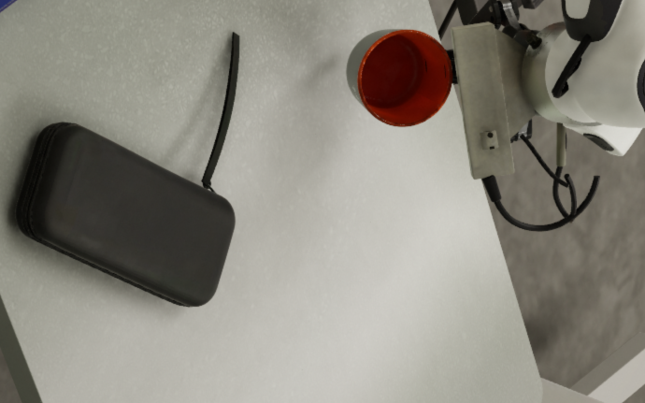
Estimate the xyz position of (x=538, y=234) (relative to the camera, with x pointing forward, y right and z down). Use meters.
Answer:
(4.128, 0.322, 0.049)

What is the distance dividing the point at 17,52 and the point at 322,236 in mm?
436

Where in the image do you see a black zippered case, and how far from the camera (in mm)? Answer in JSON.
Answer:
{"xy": [101, 200], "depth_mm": 2322}

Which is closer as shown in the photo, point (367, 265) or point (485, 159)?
point (485, 159)

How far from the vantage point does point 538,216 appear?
13.528 feet

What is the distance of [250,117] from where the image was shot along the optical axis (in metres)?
2.519

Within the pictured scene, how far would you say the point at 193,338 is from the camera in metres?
2.491

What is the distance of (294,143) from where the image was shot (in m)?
2.569

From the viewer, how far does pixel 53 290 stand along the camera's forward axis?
2.354 metres

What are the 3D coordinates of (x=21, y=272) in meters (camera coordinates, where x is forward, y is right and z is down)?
(2.323, -0.252, 0.059)

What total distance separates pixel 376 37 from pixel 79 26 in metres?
0.305

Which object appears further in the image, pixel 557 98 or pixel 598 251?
pixel 598 251

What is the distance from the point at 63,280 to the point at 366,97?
379 millimetres

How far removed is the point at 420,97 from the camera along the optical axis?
256.8 centimetres

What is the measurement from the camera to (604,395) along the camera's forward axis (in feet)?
13.136

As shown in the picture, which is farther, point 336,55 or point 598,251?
point 598,251

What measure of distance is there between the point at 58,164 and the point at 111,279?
15.7 centimetres

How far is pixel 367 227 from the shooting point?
104.80 inches
